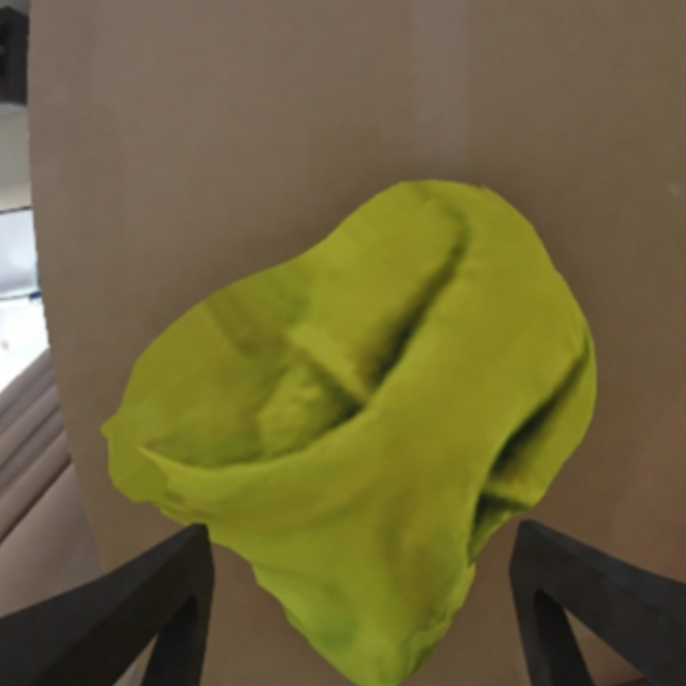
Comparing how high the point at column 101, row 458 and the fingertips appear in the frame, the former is higher.
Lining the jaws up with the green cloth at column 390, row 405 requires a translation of 0.007 meters right and 0.020 meters up.
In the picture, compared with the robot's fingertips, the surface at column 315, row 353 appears higher.
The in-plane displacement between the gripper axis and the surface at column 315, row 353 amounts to 0.010 meters left and 0.034 meters up.
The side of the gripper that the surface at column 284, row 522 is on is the left.
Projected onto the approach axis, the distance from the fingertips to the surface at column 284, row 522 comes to 0.021 meters.
